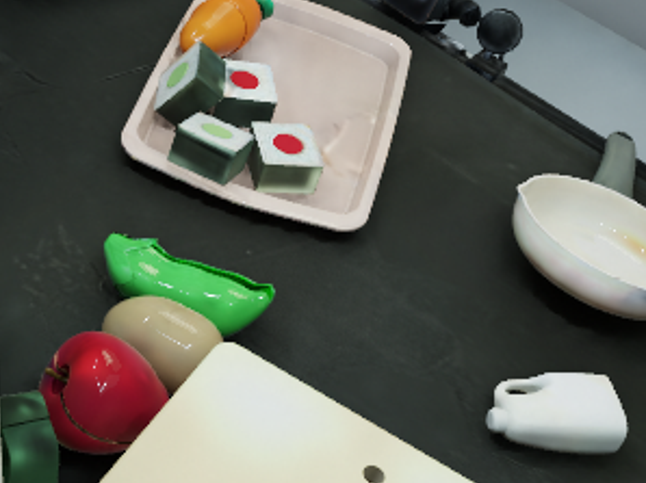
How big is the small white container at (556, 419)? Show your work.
True span ≈ 6.9 cm
Edge pixels: (488, 413), (623, 413)
Apparent span = 623 - 488 = 135 px
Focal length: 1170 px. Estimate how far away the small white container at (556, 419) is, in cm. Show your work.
Distance from the camera = focal length * true span / apparent span = 1170 * 6.9 / 135 = 59.8 cm
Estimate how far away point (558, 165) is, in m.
0.773
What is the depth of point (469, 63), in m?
0.825
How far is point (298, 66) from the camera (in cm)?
77.7
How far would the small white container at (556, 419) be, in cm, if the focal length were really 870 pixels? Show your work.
Distance from the camera = focal length * true span / apparent span = 870 * 6.9 / 135 = 44.5 cm
